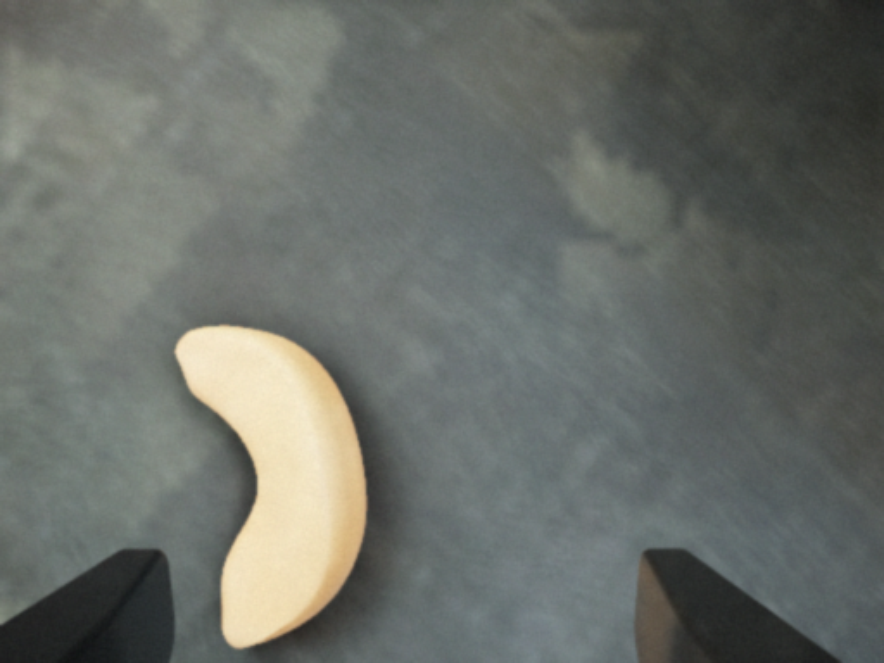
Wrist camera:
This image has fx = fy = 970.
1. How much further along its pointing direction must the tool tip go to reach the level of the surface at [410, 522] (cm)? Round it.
9 centimetres
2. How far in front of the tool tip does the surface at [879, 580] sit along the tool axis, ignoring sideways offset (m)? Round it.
0.08 metres
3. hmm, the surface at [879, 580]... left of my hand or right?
Right
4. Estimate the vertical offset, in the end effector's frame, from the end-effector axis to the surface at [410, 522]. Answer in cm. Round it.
Down by 4 centimetres
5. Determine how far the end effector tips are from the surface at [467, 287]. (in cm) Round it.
11 centimetres
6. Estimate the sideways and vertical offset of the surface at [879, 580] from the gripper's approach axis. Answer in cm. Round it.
Right by 9 centimetres, then down by 6 centimetres
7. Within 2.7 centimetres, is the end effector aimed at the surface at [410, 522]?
Nope
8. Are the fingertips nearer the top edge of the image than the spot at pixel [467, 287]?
Nope
